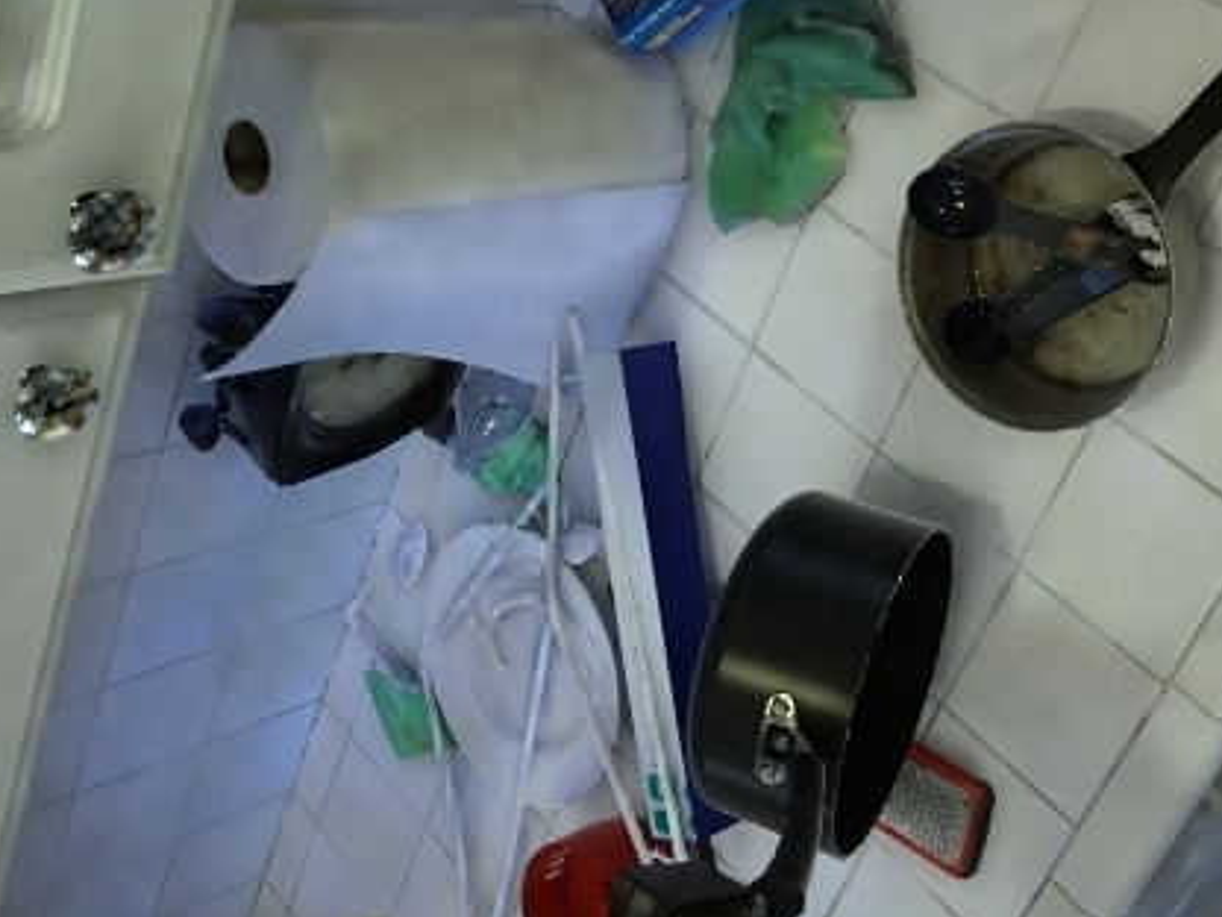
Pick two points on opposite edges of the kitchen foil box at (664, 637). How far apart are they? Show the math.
True size ≈ 31.7 cm
Edges: (626, 347), (691, 843)
Size in the image = √((691 - 626)² + (843 - 347)²) = 500 px
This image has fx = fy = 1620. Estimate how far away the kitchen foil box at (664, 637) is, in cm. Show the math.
Depth = focal length · true size / size in the image = 1620 · 31.7 / 500 = 102.7 cm
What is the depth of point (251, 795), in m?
1.404
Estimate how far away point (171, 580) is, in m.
1.174
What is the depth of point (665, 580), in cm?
104.0
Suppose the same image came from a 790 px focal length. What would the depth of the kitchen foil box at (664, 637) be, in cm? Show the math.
Depth = focal length · true size / size in the image = 790 · 31.7 / 500 = 50.1 cm
